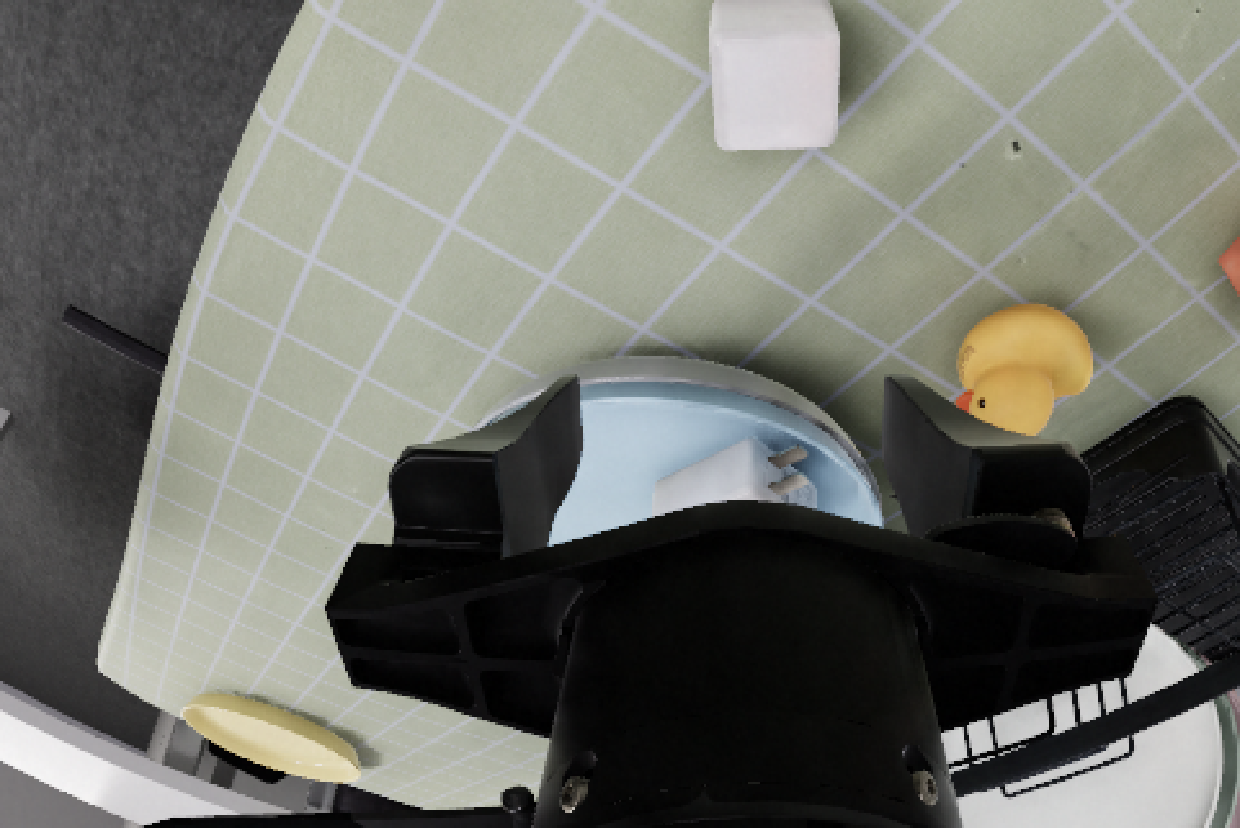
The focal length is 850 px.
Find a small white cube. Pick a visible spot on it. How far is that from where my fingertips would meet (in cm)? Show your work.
Where the fingertips would meet: at (733, 414), depth ≈ 21.7 cm
Small white cube: at (797, 68), depth ≈ 20.7 cm
Forward = object depth − fingertip depth = 20.7 − 21.7 = -1.0 cm
Right of the fingertips ≈ 1.6 cm
Down from the fingertips ≈ -8.7 cm
Distance = √(forward² + right² + down²) = √((-1.0)² + 1.6² + (-8.7)²) = 8.9 cm
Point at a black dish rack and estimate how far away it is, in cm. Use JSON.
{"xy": [1161, 486], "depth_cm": 34.7}
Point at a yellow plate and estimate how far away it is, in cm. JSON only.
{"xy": [241, 733], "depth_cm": 69.1}
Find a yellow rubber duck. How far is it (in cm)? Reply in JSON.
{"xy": [1014, 357], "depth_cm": 28.4}
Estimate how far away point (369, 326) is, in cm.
31.1
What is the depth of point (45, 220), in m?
1.172
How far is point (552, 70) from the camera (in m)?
0.241
